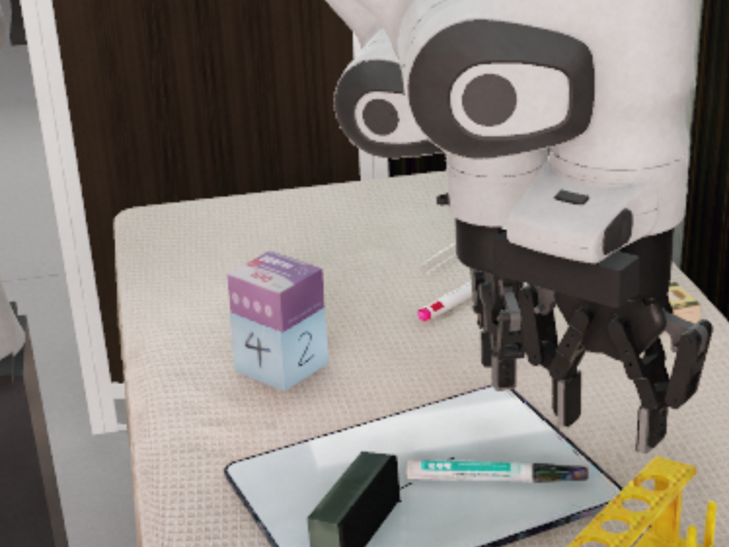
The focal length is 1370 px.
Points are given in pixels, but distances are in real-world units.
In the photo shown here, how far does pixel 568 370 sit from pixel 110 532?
158.4cm

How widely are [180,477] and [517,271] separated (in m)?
0.508

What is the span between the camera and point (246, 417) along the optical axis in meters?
1.338

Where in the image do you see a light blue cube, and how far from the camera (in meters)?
[293,361], 1.378 meters

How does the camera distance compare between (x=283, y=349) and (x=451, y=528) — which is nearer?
(x=451, y=528)

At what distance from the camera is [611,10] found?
792 millimetres

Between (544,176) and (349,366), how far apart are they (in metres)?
0.592

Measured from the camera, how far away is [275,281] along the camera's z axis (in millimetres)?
1350

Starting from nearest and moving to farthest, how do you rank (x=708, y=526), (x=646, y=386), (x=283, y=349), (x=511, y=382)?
(x=646, y=386) < (x=708, y=526) < (x=511, y=382) < (x=283, y=349)

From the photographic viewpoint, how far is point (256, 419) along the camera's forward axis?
1.334 metres

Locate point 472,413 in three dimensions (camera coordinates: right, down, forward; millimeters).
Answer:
(104, 135, 1312)

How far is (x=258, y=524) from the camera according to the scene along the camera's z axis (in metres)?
1.173

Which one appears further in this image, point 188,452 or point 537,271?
point 188,452

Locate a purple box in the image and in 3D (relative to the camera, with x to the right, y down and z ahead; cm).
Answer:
(279, 281), at (-8.3, 0.8, 134.9)

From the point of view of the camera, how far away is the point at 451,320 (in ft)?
4.911

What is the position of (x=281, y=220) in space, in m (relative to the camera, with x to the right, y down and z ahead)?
(-0.106, -0.067, 1.760)

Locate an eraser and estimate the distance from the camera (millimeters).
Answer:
(367,485), 1133 millimeters

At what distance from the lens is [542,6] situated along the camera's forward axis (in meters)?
0.798

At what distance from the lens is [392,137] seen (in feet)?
3.740

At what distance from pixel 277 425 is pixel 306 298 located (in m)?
0.131
